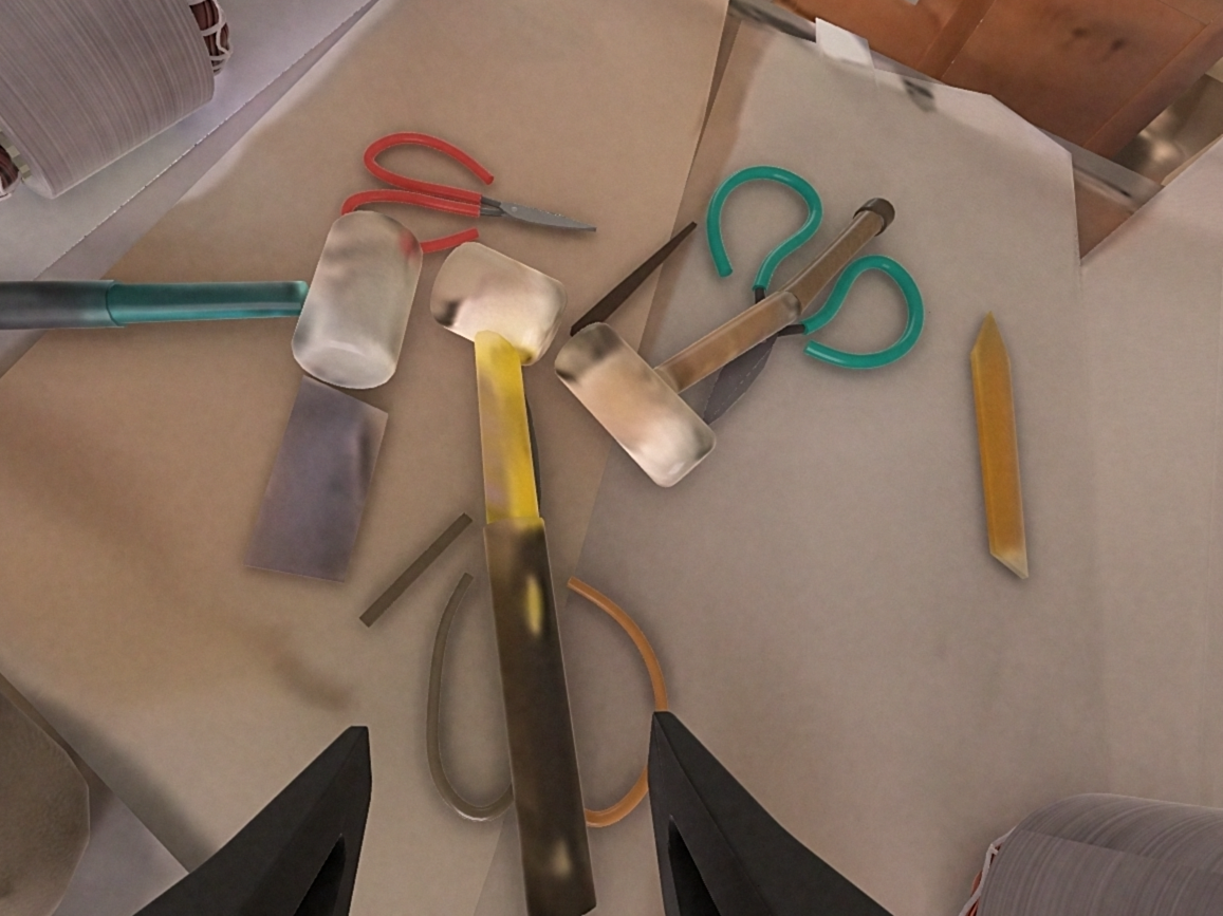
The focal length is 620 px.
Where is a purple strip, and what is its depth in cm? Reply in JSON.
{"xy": [290, 518], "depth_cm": 28.6}
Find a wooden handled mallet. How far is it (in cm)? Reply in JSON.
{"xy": [613, 391], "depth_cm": 29.7}
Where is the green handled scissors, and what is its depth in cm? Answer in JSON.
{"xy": [722, 390], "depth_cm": 33.7}
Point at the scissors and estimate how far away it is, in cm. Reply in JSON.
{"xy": [500, 804], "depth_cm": 24.3}
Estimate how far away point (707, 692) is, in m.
0.277
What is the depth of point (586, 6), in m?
0.488
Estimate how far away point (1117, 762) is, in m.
0.281
